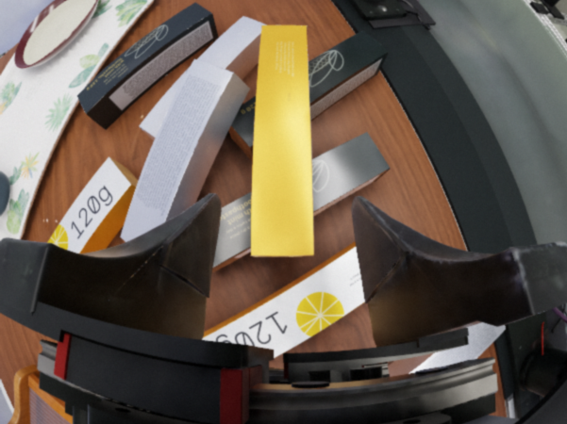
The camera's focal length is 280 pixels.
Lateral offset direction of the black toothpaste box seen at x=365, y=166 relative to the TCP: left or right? Right for the black toothpaste box seen at x=365, y=166.
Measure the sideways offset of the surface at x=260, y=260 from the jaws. 2.7 centimetres to the left or so.
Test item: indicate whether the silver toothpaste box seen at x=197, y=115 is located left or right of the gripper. Left, judging by the image.
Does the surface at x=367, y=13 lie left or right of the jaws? Easy: right.
